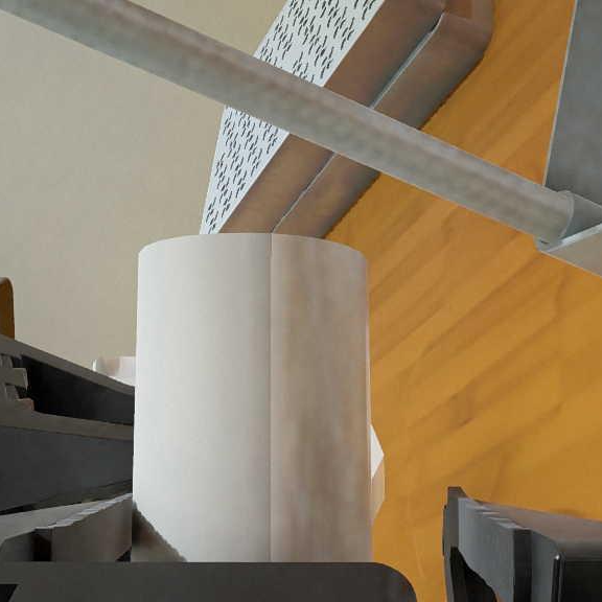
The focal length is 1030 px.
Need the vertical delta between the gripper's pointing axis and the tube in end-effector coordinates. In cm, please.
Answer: up 7.1
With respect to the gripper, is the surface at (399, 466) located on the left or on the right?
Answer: right
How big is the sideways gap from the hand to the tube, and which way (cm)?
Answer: left 0.3
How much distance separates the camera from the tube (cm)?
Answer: 29.2
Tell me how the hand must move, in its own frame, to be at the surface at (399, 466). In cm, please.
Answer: right 4.2, down 13.2, forward 31.6
